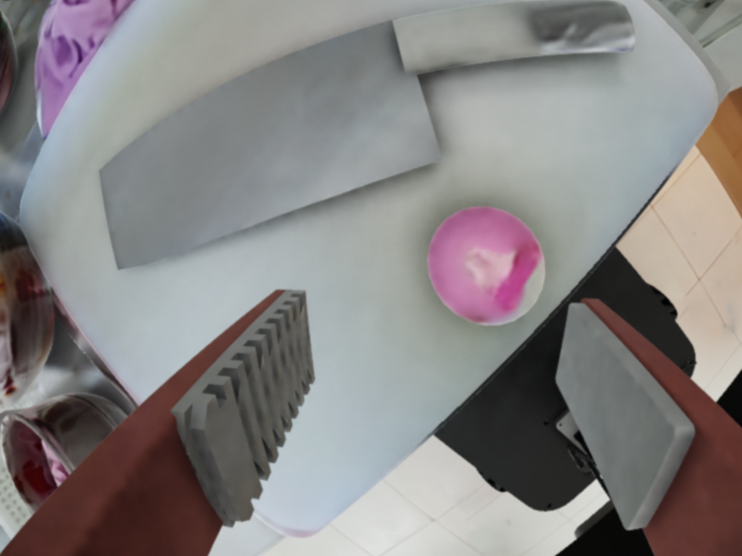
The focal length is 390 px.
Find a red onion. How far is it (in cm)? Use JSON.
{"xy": [494, 248], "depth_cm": 13.8}
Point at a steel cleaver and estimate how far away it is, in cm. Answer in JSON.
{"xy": [274, 133], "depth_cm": 16.3}
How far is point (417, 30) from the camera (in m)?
0.14
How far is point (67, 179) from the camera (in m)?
0.17
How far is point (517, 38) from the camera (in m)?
0.14
